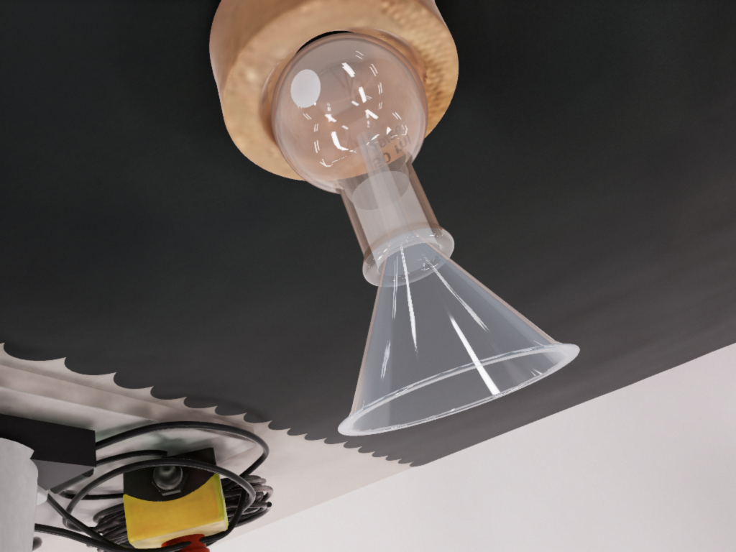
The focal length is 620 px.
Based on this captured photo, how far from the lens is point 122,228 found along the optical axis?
0.903 feet

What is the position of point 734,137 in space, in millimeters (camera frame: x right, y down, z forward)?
(203, -77, 346)

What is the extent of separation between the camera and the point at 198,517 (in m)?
0.482

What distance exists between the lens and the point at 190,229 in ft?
0.946

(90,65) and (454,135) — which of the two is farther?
(454,135)

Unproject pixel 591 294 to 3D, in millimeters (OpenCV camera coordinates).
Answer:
(174, 14, 484)

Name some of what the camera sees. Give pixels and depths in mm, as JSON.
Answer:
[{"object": "clear round bottom flask", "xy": [364, 149], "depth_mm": 181}, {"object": "clear funnel", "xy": [430, 374], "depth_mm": 136}]

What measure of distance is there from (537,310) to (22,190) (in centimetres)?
36.4

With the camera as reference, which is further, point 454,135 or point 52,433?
point 52,433

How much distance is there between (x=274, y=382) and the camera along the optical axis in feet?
1.532

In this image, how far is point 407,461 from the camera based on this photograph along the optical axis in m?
0.799

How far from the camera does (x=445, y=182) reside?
1.018 ft

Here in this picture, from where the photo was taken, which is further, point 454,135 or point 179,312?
point 179,312

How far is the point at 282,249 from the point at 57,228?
10.4cm

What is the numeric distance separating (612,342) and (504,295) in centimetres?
21.7

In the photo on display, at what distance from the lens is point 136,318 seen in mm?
340

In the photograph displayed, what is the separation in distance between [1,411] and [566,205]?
1.139 feet

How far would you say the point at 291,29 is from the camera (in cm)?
17.6
